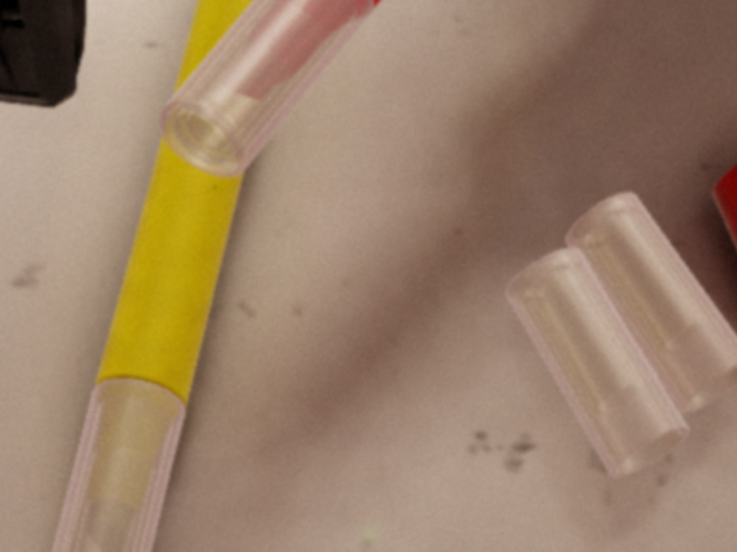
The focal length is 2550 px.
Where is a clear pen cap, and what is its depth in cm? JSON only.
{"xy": [554, 306], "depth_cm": 42.6}
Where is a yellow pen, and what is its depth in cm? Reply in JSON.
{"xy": [184, 209], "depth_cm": 41.9}
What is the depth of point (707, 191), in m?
0.461
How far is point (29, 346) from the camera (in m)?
0.418
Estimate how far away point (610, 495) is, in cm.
42.5
